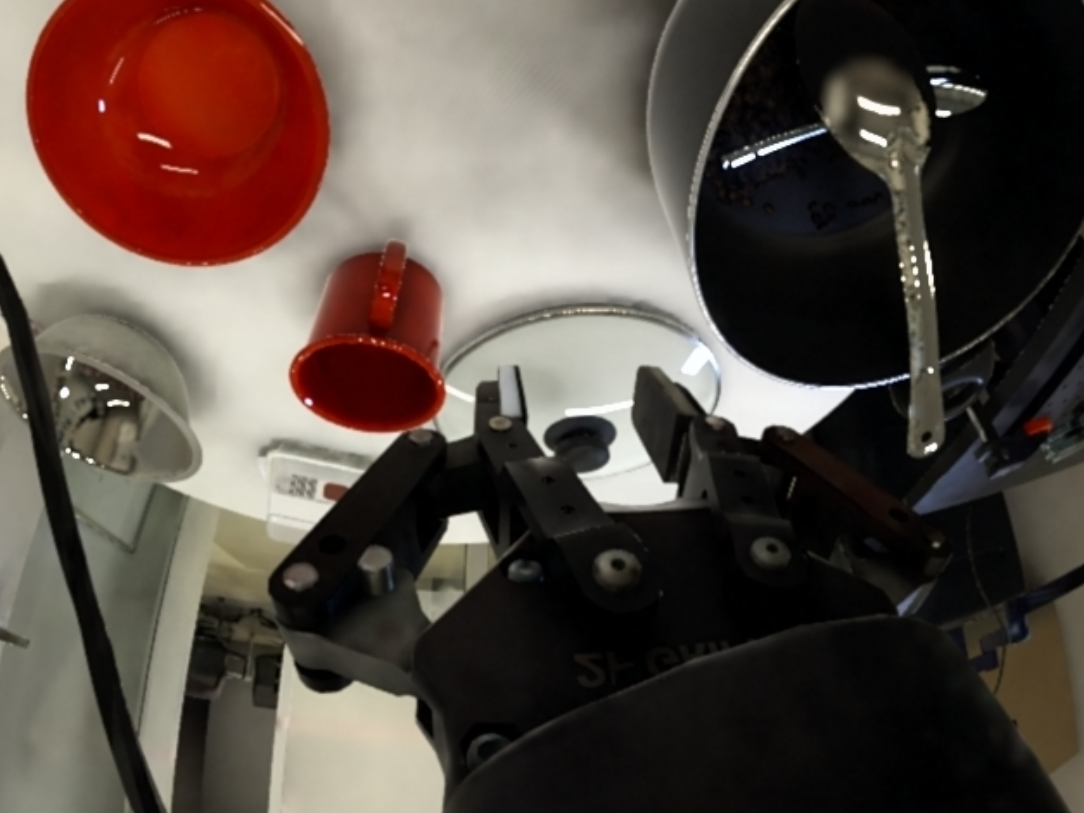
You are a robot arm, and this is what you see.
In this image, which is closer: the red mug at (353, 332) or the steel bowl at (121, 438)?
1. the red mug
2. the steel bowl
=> 1. the red mug
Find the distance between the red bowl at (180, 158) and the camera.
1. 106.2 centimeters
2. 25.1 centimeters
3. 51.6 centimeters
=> 2. 25.1 centimeters
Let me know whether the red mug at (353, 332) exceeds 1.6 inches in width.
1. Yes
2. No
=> 1. Yes
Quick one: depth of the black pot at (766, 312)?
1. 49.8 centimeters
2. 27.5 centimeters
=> 2. 27.5 centimeters
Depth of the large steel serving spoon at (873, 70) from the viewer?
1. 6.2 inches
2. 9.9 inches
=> 1. 6.2 inches
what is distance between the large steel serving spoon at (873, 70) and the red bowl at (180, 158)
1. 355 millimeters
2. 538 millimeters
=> 1. 355 millimeters
